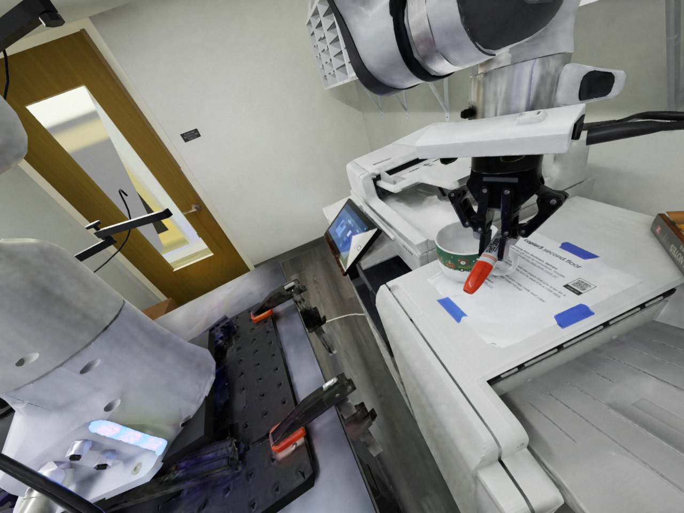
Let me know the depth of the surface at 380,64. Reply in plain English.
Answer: The depth of the surface at 380,64 is 250 millimeters.
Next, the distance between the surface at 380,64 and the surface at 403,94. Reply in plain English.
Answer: The segment joining the surface at 380,64 and the surface at 403,94 has a length of 1519 millimeters.
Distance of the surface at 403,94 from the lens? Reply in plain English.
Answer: From the viewpoint of this photo, the surface at 403,94 is 1499 millimeters away.
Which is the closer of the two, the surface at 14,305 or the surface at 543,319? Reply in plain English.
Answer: The nearer to the camera, of the surface at 14,305 and the surface at 543,319, is the surface at 14,305.
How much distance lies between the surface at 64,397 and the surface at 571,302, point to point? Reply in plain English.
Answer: The surface at 64,397 and the surface at 571,302 are 669 millimeters apart.
